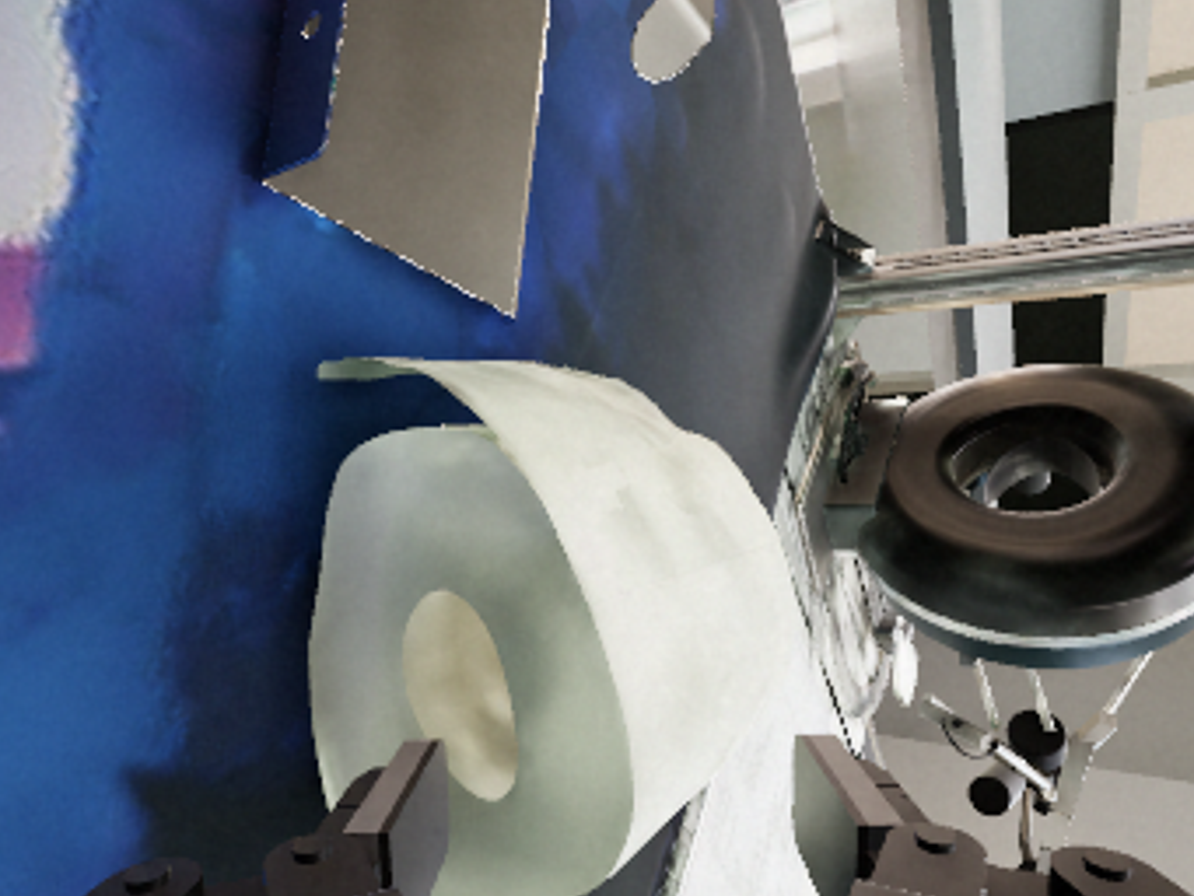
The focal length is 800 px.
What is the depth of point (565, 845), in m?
0.166
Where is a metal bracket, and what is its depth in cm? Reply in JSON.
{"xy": [379, 5], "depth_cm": 21.2}
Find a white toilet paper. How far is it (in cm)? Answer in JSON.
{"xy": [467, 565], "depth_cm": 17.2}
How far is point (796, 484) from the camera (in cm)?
54.4
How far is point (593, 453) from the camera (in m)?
0.187
